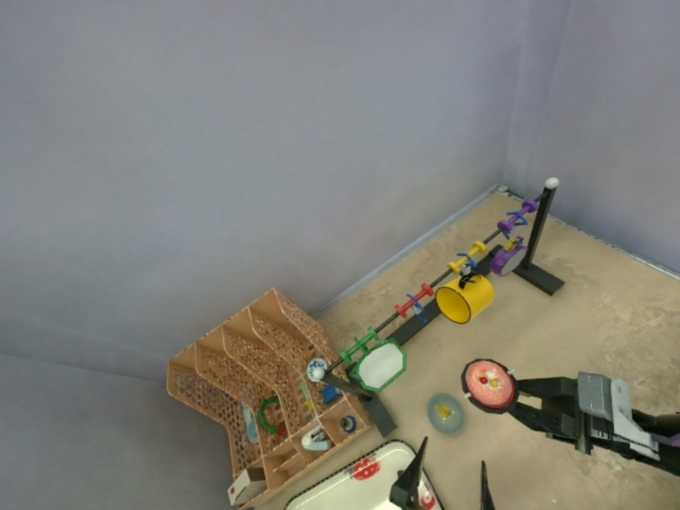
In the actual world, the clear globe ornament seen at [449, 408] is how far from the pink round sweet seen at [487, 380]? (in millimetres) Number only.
254
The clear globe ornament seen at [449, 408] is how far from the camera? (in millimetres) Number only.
527
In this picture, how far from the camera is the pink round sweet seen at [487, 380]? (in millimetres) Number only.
331
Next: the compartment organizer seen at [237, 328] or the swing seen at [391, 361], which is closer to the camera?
swing
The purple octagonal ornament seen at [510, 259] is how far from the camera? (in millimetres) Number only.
544
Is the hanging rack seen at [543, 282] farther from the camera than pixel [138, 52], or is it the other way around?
hanging rack seen at [543, 282]
